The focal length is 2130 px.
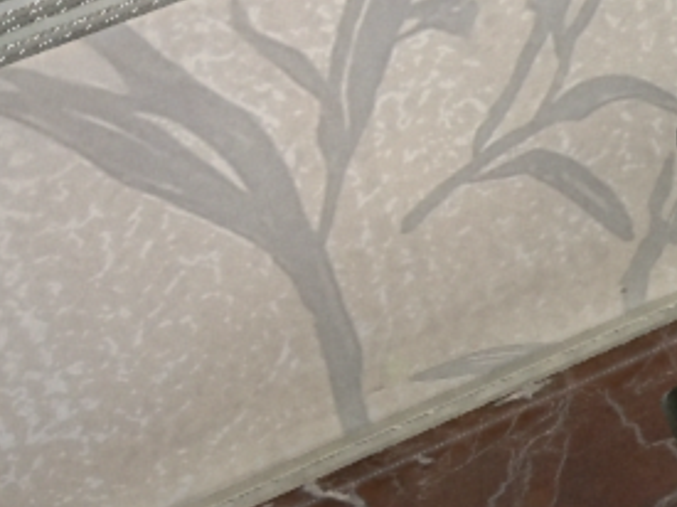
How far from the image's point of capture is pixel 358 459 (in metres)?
1.35

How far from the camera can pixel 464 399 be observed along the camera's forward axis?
54.54 inches

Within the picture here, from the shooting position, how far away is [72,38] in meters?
1.07

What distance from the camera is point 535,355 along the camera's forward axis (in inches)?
54.96

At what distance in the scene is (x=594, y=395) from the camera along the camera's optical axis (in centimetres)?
133.5

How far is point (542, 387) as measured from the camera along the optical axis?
1.35 m

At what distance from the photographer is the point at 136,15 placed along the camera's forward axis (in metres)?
1.08

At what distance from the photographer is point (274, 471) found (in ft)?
4.46

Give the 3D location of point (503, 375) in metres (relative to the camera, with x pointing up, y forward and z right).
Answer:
(-0.080, 1.388, 0.108)

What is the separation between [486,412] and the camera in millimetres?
1340
